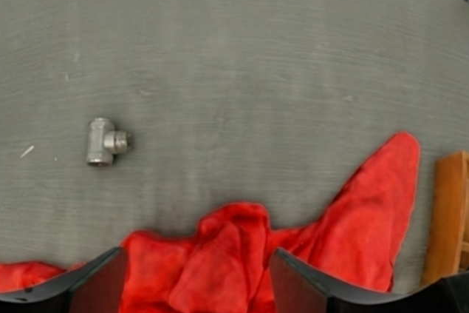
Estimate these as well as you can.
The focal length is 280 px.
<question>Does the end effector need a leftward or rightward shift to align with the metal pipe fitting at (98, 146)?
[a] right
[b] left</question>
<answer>b</answer>
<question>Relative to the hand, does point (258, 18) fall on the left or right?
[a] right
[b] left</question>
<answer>a</answer>
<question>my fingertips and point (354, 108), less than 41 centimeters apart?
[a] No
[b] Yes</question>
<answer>b</answer>
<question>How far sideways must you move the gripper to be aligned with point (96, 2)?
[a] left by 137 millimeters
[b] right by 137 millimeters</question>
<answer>a</answer>
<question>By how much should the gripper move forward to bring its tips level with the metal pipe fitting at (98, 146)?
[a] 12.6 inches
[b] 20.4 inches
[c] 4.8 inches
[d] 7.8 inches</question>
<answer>c</answer>
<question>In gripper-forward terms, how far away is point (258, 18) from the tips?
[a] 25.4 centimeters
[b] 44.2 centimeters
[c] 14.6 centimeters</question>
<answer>a</answer>
